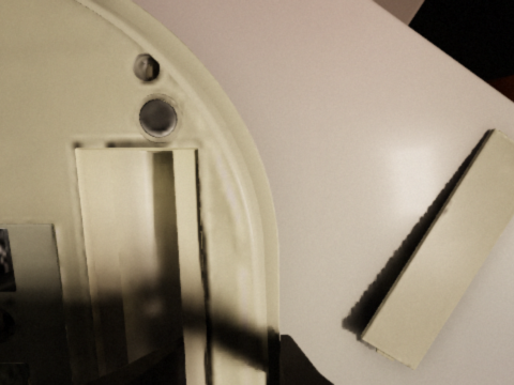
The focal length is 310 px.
What is the battery cover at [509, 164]'s position relative to the fingertips, in the tool frame?
Answer: The end effector reaches the battery cover with its fingertips after moving 11 centimetres to the right, 6 centimetres up and 5 centimetres forward.
